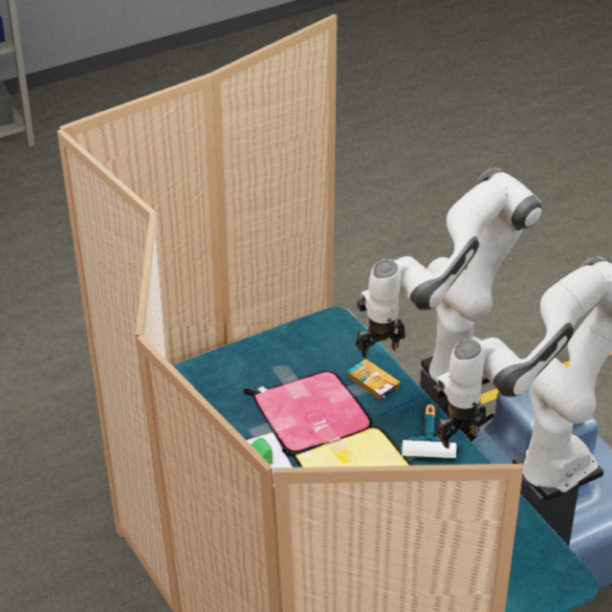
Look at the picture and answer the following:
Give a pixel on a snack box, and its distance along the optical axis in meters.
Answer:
(371, 374), 4.773 meters

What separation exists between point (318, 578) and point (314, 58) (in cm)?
186.5

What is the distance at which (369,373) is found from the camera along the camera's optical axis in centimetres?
477.7

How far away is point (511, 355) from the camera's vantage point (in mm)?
3962

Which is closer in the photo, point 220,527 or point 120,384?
point 220,527

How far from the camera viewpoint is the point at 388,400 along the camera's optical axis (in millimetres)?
4719

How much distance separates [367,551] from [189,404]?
50.8 cm

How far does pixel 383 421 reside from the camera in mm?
4647

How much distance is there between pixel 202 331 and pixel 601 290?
1446mm

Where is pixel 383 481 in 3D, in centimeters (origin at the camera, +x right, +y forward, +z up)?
(16.2, 317.2, -36.5)

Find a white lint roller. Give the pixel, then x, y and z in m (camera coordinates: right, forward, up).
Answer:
[419, 444], at (0.335, 4.503, -0.408)

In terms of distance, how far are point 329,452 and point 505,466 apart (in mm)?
1422

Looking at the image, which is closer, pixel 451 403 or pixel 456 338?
pixel 451 403

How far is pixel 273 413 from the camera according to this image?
183.79 inches

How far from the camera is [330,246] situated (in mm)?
5176

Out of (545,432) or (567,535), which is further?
(567,535)

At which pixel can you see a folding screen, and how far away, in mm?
[254, 185], 4739 mm

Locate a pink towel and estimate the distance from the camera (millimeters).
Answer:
[328,403], 4704 millimeters

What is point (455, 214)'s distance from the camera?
4.328 m

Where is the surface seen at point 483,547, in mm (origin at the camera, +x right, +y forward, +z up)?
(386, 3321, -526)

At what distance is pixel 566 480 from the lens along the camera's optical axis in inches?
174.00
